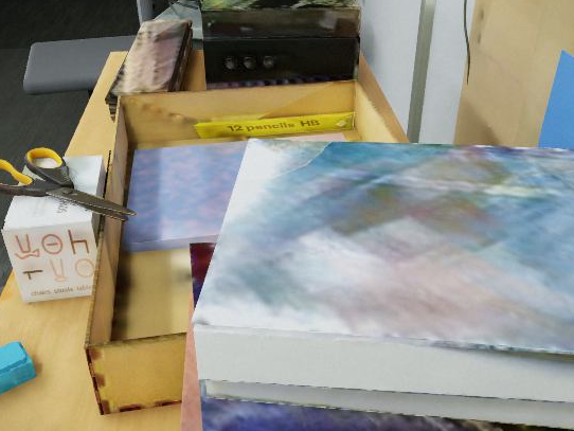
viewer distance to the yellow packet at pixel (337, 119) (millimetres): 956
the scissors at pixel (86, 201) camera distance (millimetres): 624
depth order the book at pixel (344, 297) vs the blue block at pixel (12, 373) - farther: blue block
